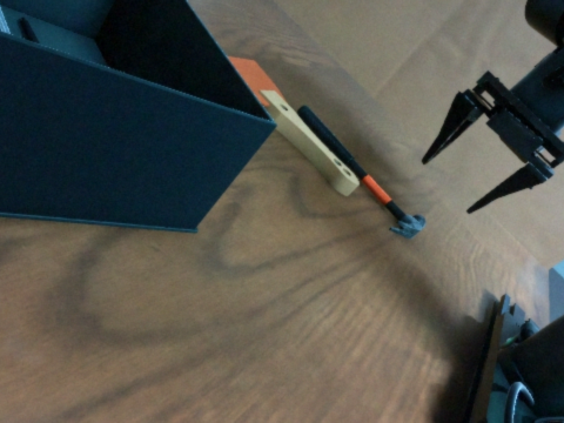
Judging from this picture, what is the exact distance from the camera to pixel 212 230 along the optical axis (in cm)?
30.4

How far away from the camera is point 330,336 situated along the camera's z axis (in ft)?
1.01

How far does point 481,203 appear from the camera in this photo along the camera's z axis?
0.50 meters

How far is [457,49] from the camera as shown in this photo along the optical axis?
2.883 feet

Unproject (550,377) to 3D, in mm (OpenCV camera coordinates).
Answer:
(171, 106, 342)

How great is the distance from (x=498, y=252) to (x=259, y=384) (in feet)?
1.94

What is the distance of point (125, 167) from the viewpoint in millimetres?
221

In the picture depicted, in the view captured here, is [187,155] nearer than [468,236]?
Yes

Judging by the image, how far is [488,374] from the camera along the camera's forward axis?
0.36 meters

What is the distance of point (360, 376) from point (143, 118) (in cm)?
19.1

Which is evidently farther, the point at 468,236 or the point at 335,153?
the point at 468,236

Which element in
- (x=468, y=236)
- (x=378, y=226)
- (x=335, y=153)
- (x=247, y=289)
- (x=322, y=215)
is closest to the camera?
(x=247, y=289)

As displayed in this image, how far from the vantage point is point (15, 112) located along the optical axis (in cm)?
17.3

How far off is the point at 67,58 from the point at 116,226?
0.331ft

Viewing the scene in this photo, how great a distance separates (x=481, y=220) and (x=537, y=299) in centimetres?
15.7

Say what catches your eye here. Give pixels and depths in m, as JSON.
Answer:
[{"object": "black hammer", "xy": [306, 115], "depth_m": 0.562}]

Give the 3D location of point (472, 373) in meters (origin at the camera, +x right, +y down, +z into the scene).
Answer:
(0.145, 0.123, 0.404)

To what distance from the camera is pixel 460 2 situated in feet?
2.85
